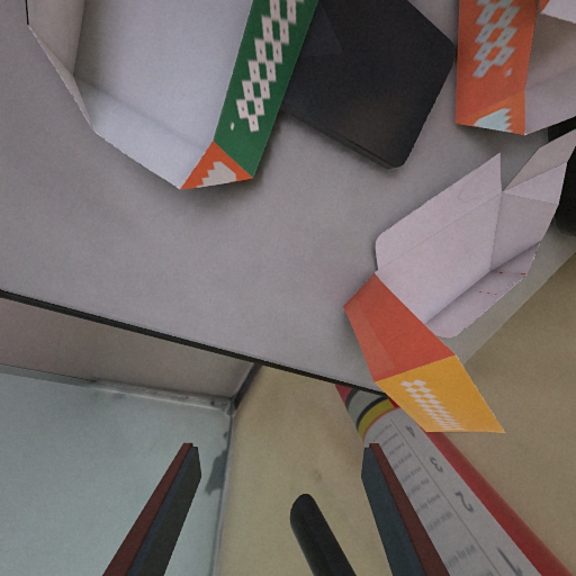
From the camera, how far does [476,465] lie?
24.8 centimetres

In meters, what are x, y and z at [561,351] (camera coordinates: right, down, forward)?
(0.354, 0.082, 0.222)

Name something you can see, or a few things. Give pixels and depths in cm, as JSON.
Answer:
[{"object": "half folded cardboard box", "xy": [399, 305], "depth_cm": 11.6}, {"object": "black phone", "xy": [341, 75], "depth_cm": 10.9}]

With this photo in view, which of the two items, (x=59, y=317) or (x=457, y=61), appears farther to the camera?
(x=59, y=317)

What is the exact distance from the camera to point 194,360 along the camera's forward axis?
3.857ft

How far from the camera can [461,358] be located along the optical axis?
0.254m

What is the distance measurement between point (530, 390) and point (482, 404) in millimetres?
275

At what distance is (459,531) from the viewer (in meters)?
0.164

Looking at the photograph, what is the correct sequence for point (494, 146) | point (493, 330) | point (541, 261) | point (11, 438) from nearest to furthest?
point (494, 146) → point (541, 261) → point (493, 330) → point (11, 438)

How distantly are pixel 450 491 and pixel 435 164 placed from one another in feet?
1.078

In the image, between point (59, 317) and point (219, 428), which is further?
point (219, 428)

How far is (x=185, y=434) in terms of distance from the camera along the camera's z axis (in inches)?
45.01

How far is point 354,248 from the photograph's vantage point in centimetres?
16.4

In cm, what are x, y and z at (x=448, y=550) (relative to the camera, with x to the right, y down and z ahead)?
(15.1, 24.8, 16.2)

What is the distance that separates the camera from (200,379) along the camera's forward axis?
1246 mm

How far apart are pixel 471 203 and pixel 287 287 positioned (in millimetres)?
167

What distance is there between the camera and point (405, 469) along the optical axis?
0.696ft
